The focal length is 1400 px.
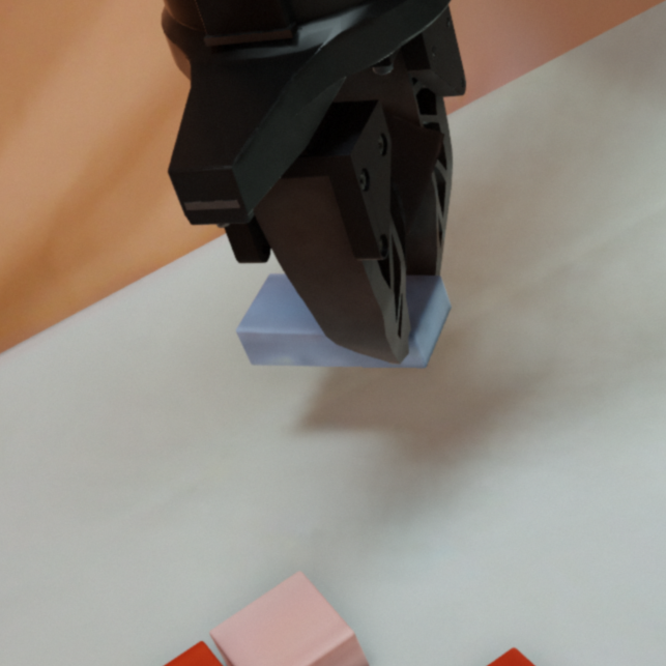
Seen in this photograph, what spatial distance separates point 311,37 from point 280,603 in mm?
150

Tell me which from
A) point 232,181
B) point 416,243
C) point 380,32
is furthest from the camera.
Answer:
point 416,243

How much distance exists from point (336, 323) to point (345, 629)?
0.079m

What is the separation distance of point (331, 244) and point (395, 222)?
2.8cm

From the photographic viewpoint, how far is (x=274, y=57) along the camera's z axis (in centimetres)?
31.4

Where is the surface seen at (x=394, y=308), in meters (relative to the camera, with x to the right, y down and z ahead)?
(0.016, -0.007, 0.369)

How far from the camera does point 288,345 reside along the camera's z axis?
411mm

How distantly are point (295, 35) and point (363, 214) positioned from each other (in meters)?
0.045

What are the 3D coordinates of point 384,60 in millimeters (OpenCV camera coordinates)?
(13, -70, 360)

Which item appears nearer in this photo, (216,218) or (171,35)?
(216,218)

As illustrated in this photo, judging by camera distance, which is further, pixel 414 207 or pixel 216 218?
pixel 414 207

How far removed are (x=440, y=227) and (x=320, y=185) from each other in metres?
0.085

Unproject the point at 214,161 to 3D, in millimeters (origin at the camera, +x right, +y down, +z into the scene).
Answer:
(-25, -36, 294)

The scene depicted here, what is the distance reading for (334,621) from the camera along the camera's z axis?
36.2 cm

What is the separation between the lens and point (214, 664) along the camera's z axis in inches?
14.17

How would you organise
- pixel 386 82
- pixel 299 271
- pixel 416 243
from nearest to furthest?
pixel 299 271
pixel 386 82
pixel 416 243

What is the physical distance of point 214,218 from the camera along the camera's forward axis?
301 millimetres

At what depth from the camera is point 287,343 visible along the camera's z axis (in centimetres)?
41.1

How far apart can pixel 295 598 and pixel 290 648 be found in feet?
0.054

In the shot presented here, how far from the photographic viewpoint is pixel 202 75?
31.8cm

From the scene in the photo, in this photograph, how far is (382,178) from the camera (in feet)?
1.116

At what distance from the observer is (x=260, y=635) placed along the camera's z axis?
0.365 meters
